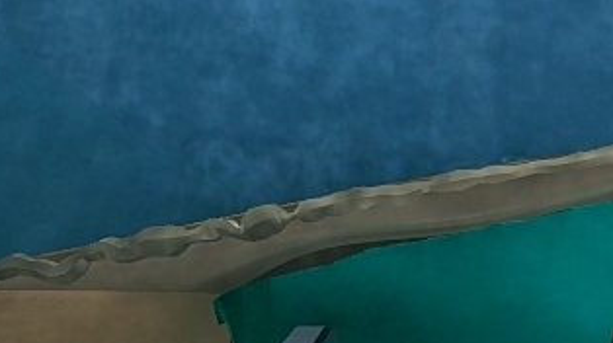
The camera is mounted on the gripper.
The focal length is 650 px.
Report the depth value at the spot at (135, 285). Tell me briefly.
Depth: 18.7 cm.
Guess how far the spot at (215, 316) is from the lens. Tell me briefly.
Looks like 25.8 cm.
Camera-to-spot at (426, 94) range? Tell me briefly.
26.7 cm.
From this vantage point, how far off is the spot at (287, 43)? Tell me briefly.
The camera is 28.4 cm from the spot at (287, 43).
